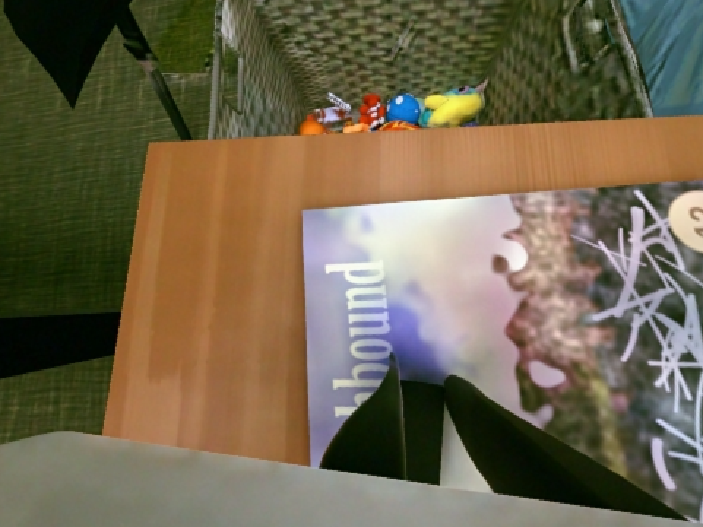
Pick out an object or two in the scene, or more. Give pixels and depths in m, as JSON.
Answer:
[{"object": "yellow plush toy", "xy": [469, 98], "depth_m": 0.583}, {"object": "toy fire engine", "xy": [328, 118], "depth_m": 0.641}]

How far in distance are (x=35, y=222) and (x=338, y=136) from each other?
1114 mm

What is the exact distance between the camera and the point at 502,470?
81 millimetres

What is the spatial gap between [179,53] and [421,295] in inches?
43.65

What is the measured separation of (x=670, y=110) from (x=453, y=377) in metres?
0.62

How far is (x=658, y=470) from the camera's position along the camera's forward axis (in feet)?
0.43

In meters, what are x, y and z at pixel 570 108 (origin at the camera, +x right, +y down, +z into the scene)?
(0.314, -0.222, 0.364)

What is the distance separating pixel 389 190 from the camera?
0.17 m

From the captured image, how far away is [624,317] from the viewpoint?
5.61 inches

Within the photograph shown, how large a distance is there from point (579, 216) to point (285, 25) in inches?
23.16

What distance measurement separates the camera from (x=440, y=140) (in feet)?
0.57

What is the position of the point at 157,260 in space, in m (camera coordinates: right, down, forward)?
(-0.143, -0.002, 0.184)

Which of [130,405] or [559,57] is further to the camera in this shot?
[559,57]

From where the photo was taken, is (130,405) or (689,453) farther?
(130,405)

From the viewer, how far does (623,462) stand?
0.13 meters

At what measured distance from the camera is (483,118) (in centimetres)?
60.8

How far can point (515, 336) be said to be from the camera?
14.7 centimetres

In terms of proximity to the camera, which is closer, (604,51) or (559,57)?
(604,51)
